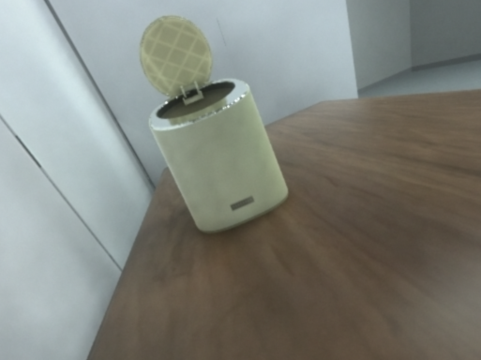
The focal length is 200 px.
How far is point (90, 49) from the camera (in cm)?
54.2
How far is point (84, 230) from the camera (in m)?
0.304
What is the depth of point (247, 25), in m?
0.590
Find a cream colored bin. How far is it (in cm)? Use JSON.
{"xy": [223, 142], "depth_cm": 20.0}
